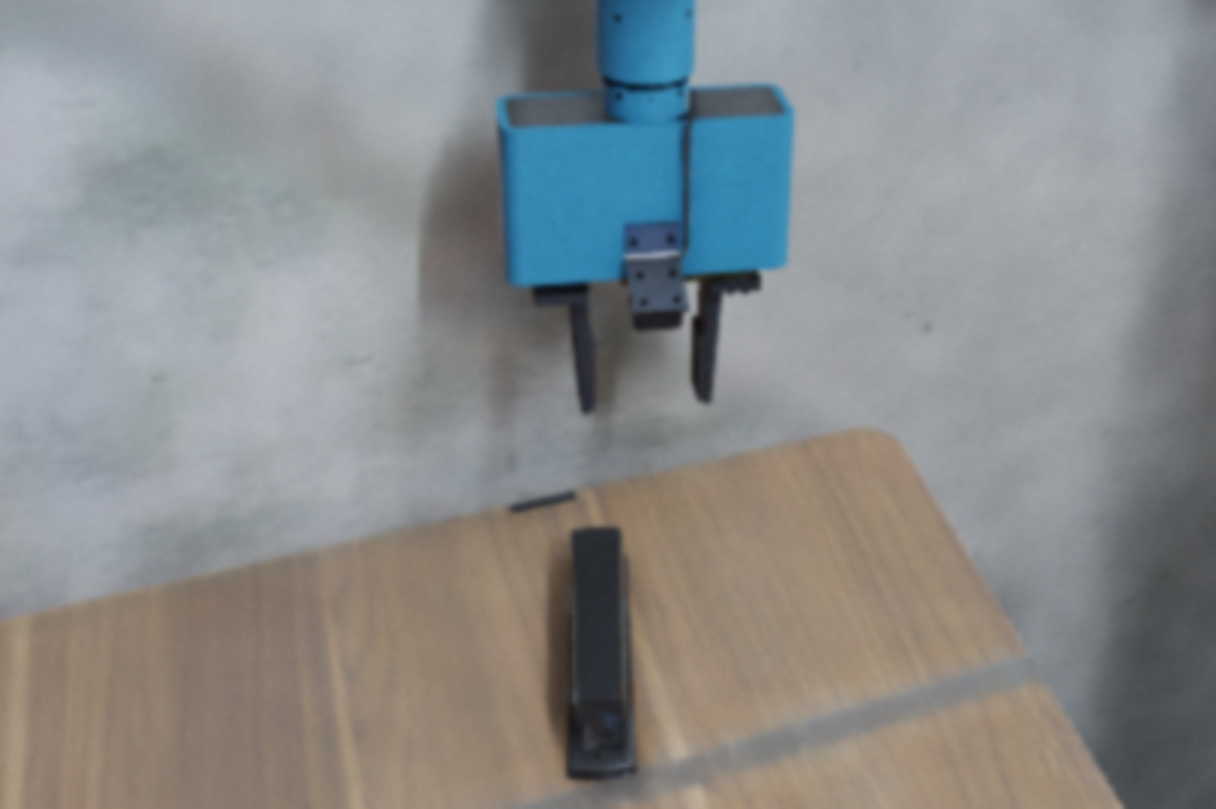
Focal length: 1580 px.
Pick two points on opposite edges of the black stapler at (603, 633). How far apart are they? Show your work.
True span ≈ 15.0 cm
Edges: (603, 527), (603, 778)
Apparent span = 778 - 527 = 251 px
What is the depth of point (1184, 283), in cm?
113.5
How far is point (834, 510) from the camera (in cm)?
103.3
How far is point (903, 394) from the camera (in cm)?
109.7
